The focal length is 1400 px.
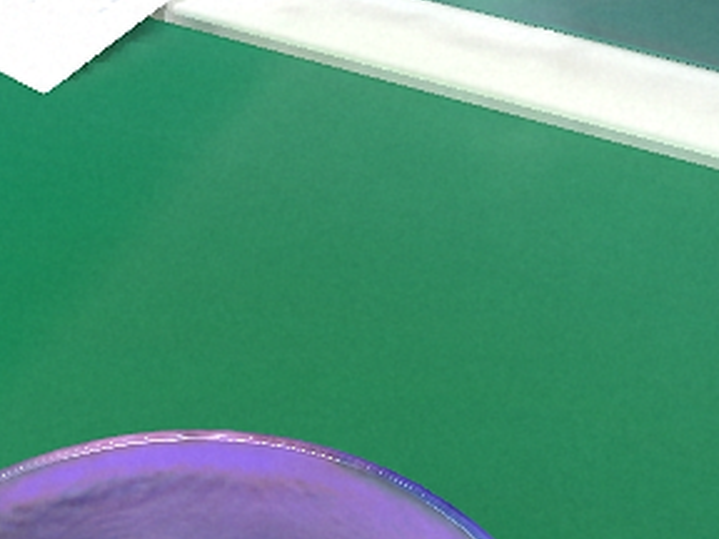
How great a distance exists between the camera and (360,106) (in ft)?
1.550

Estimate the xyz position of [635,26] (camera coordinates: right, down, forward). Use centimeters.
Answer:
(9.9, -8.7, 50.7)

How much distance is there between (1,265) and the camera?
15.96 inches

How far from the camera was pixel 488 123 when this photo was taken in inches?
18.42

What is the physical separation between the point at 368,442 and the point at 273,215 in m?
0.094

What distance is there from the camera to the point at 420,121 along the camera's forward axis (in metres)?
0.467

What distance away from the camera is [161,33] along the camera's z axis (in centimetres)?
50.0

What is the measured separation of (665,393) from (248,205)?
137 mm

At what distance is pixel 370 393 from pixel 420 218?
2.95 inches

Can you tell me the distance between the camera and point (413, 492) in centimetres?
22.3

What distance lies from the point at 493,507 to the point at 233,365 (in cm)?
8.1

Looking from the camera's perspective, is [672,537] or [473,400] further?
[473,400]

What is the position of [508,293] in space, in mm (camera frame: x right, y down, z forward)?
(43, 7, 407)

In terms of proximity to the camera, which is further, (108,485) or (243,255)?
(243,255)

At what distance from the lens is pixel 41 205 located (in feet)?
1.399

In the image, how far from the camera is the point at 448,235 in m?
0.424

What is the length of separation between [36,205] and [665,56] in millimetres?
224

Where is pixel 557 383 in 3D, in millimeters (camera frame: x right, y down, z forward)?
(53, 31, 381)

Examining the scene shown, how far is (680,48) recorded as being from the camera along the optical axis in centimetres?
49.7

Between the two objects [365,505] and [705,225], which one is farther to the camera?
[705,225]

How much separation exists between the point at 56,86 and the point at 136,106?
3.1 cm

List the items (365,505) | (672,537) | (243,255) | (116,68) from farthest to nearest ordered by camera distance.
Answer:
(116,68) > (243,255) > (672,537) > (365,505)

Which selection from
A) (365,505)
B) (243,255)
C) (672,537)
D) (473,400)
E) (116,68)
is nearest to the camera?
(365,505)
